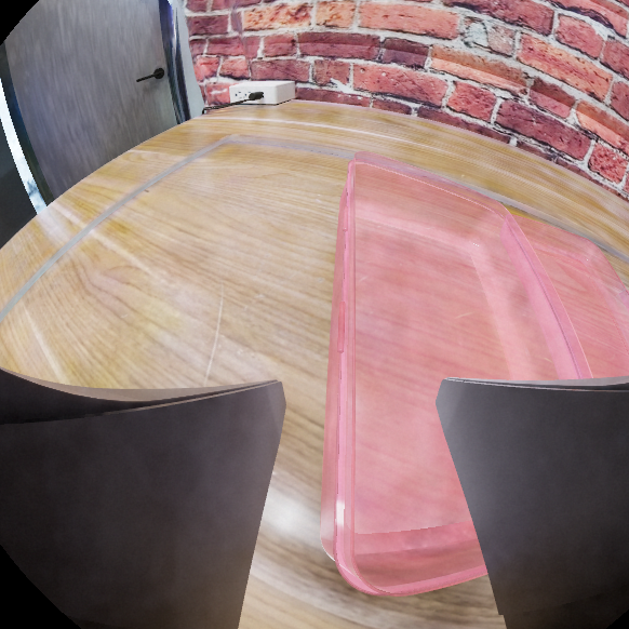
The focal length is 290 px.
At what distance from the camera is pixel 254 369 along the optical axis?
0.495 ft

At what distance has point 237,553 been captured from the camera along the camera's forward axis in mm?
44

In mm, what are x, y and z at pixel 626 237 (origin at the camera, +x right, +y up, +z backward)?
(415, 96, -218)

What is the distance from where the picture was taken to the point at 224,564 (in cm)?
3.8

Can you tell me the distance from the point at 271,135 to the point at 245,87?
10.89 inches

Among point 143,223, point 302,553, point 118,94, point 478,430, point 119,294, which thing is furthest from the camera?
point 118,94

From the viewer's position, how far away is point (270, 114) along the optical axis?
1.479 feet

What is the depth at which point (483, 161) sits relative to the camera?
312mm

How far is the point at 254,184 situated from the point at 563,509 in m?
0.310

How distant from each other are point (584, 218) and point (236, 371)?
40.9 cm

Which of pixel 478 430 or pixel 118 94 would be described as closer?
pixel 478 430

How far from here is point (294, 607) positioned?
79 mm

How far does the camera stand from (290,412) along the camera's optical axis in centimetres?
13.6

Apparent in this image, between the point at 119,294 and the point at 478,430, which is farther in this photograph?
the point at 119,294

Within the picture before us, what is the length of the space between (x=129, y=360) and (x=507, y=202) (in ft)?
1.189

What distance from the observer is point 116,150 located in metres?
1.216

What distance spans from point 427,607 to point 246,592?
76 millimetres

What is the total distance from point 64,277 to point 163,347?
0.538ft

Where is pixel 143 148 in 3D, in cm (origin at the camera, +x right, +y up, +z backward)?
(-31.5, 28.5, -40.1)

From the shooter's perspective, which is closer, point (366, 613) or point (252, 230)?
point (366, 613)

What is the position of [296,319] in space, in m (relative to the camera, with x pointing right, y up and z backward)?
(-0.010, -0.003, -0.169)

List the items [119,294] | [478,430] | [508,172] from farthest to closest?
[508,172] → [119,294] → [478,430]

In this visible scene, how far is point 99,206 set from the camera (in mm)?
281
